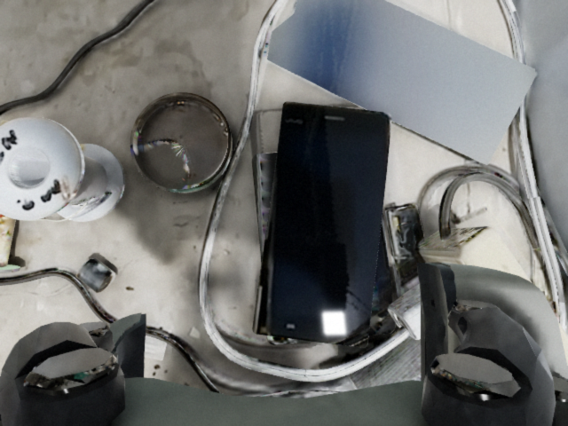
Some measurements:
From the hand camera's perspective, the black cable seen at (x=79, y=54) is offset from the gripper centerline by 15.5 centimeters up.
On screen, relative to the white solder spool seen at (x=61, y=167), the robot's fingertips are lower.
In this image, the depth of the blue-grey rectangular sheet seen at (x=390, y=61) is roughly 18.2 centimeters.
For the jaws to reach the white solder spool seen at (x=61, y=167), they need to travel 10.9 centimeters to the left, 7.2 centimeters up and 2.4 centimeters forward.
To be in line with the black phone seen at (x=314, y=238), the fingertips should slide 1.9 centimeters to the right.
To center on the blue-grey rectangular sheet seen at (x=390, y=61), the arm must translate right.
